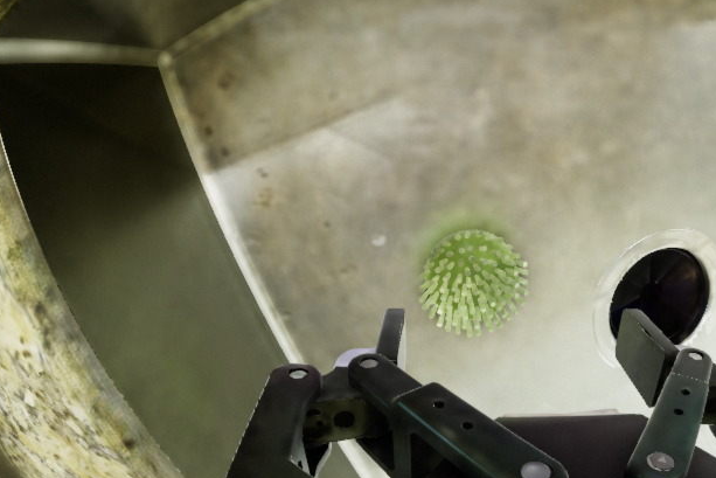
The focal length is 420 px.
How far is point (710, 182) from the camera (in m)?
0.23
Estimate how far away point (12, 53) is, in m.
0.10
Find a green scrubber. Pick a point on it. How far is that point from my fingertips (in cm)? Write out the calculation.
Where the fingertips would meet: at (511, 318), depth ≈ 16.8 cm
Green scrubber: at (475, 260), depth ≈ 22.9 cm
Ahead = object depth - fingertip depth = 22.9 - 16.8 = 6.1 cm
Right of the fingertips ≈ -0.7 cm
Down from the fingertips ≈ -2.6 cm
Total distance = sqrt(ahead^2 + right^2 + down^2) = sqrt(6.1^2 + (-0.7)^2 + (-2.6)^2) = 6.7 cm
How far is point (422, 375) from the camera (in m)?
0.29
